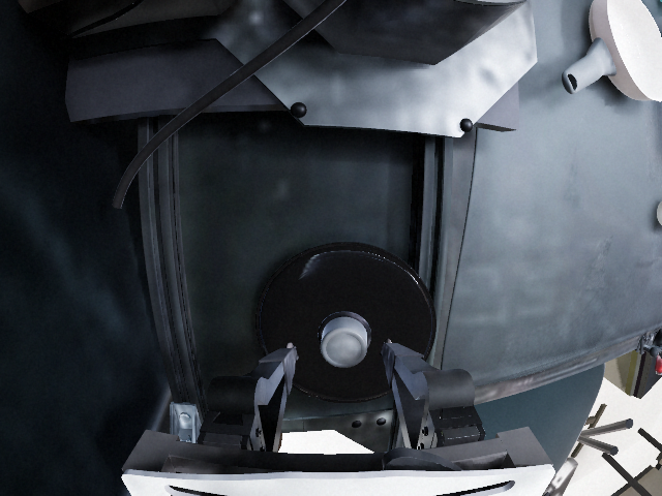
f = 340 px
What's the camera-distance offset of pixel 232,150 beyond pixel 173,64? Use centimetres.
4.9
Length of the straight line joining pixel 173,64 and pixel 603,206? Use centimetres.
35.5
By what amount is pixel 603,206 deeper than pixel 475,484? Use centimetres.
16.2
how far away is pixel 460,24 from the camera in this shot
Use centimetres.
10.3
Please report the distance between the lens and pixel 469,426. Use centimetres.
10.5
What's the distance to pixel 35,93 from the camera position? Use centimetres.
10.6
